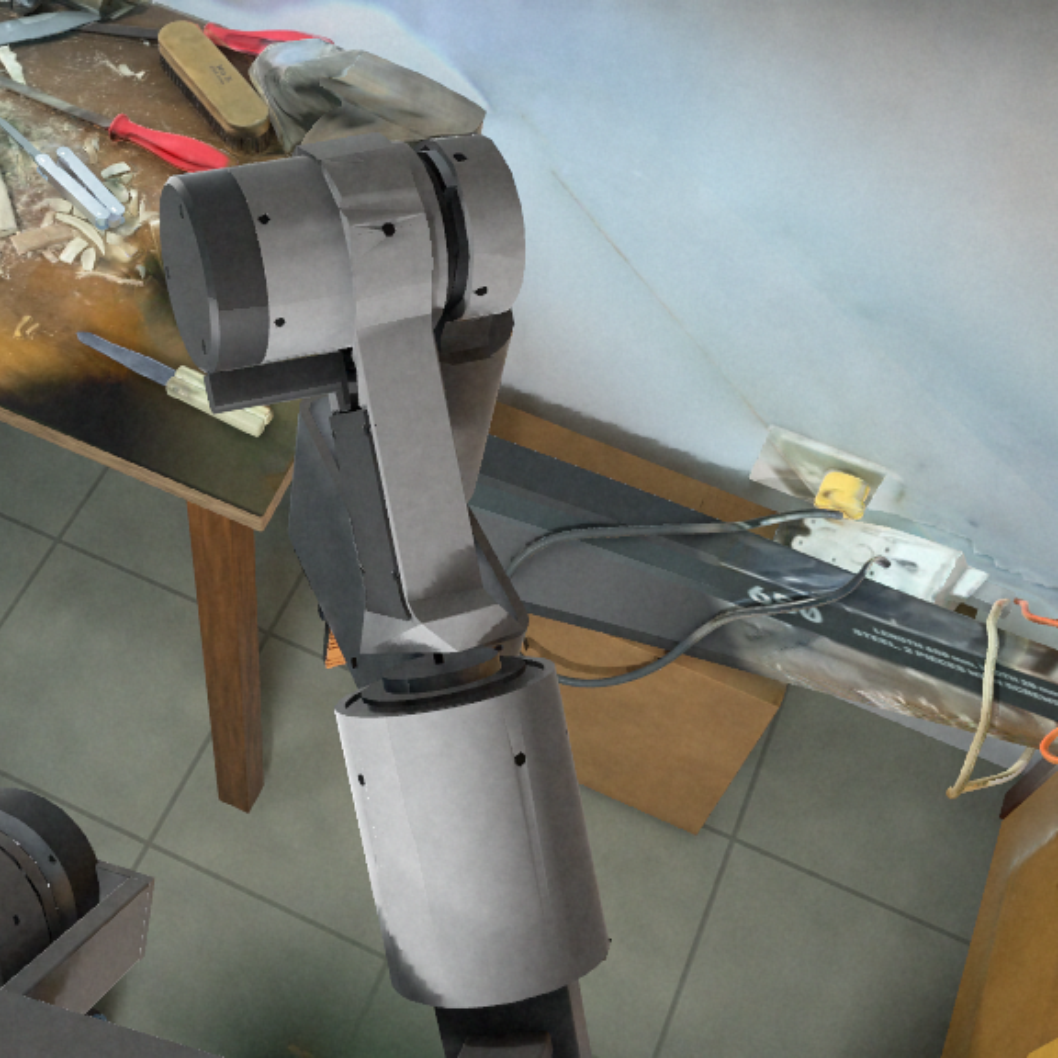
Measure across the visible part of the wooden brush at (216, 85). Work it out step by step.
Real size ≈ 5.0 cm
Edges: (193, 106), (236, 69)
Size in pixels = √((236 − 193)² + (106 − 69)²) = 57 px
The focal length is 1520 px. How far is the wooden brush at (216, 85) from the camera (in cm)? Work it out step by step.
Depth = focal length × real size ÷ size in pixels = 1520 × 5.0 ÷ 57 = 133.3 cm
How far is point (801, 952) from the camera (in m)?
1.686
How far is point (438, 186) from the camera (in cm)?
45.7
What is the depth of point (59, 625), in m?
1.867
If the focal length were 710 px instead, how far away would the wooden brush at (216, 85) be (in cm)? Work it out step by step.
Depth = focal length × real size ÷ size in pixels = 710 × 5.0 ÷ 57 = 62.3 cm
